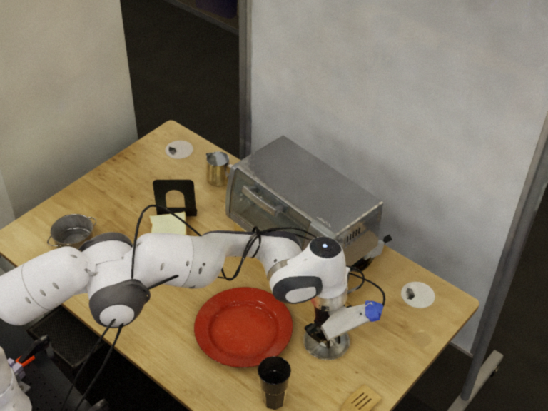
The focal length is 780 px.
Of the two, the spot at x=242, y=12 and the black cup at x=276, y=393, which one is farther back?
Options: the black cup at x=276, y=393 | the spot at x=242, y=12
the spot at x=242, y=12
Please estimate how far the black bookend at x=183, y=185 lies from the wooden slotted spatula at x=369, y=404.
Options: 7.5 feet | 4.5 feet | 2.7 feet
2.7 feet
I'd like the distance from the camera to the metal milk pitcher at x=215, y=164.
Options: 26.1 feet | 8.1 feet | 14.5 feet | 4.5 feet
8.1 feet
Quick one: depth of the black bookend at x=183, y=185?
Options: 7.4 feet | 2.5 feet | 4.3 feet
7.4 feet
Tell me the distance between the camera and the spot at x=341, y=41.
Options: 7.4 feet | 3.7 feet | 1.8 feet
7.4 feet
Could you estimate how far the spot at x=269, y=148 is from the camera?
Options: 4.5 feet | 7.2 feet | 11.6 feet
7.2 feet
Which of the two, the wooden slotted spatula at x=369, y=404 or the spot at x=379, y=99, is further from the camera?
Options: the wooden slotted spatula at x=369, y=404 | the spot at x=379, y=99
the spot at x=379, y=99
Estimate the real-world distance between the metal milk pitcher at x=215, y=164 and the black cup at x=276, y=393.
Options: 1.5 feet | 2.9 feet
2.9 feet
